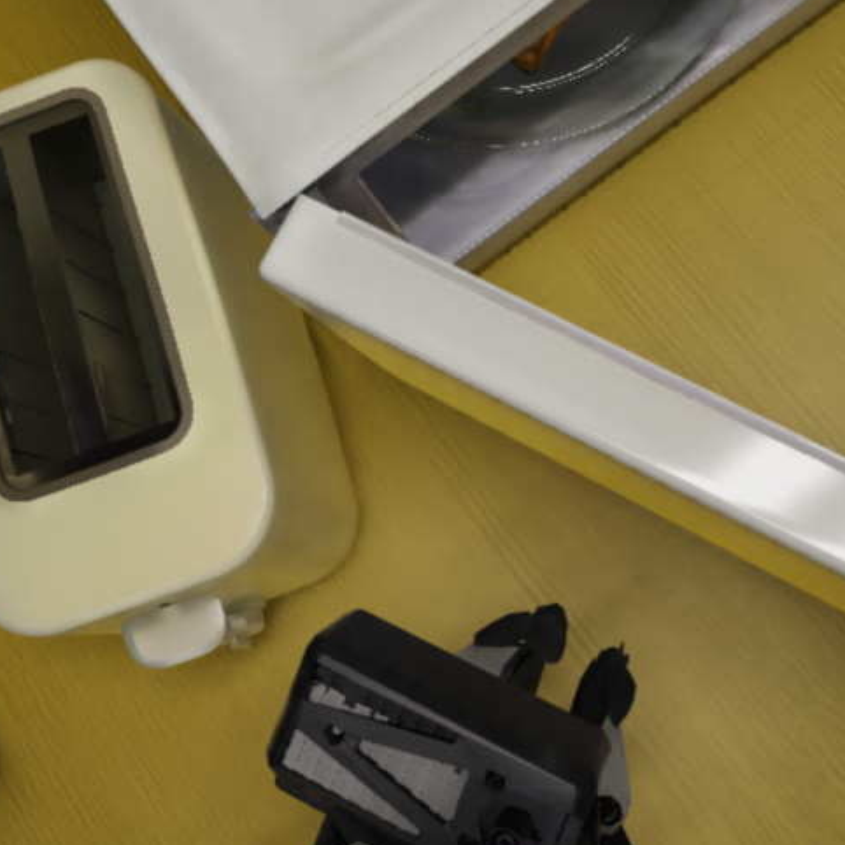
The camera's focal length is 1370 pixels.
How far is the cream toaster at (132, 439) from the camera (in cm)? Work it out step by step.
Actual span ~ 24.6 cm
Edge pixels: (34, 77), (192, 658)
Span in pixels = sqrt((192 - 34)**2 + (658 - 77)**2) = 602 px
Depth = focal length * actual span / span in pixels = 1370 * 24.6 / 602 = 56.0 cm
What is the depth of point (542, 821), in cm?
28.1
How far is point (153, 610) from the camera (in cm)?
54.8
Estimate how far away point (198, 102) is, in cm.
46.3
